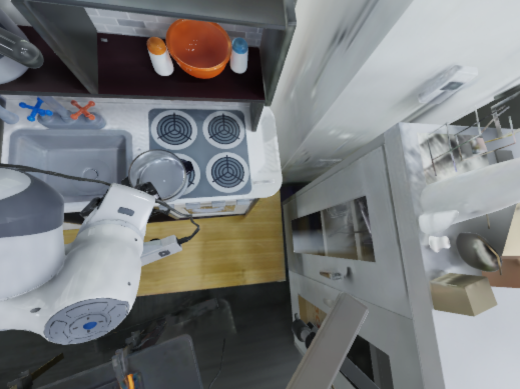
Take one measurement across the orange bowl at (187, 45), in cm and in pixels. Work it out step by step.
Physical size: about 10.6 cm
Edges: (166, 45), (231, 53)
Size in pixels = sqrt((231 - 166)^2 + (53 - 45)^2) = 65 px
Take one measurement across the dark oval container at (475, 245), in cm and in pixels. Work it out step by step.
Physical size: about 5.9 cm
Edges: (469, 265), (490, 244)
Size in pixels = sqrt((490 - 469)^2 + (265 - 244)^2) = 30 px
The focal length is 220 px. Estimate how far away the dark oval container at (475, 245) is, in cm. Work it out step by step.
Depth = focal length * physical size / size in pixels = 220 * 5.9 / 30 = 43.3 cm
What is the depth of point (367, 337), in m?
0.671
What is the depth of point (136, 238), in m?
0.340
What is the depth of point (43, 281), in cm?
24.7
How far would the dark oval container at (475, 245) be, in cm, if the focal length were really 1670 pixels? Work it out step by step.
Depth = focal length * physical size / size in pixels = 1670 * 5.9 / 30 = 328.4 cm
